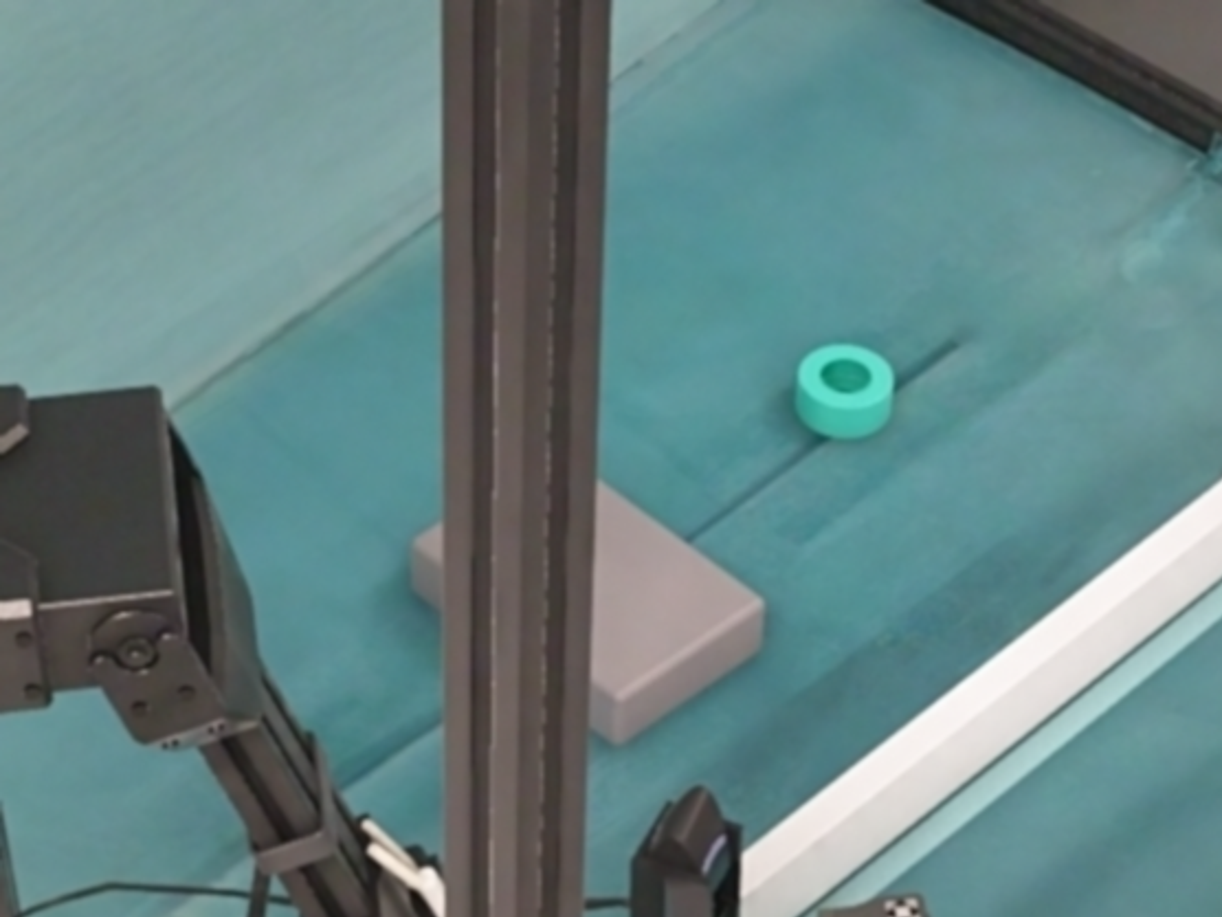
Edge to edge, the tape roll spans 4 cm.
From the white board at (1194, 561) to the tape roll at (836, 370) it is 21 cm.
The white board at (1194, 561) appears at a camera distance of 182 cm.
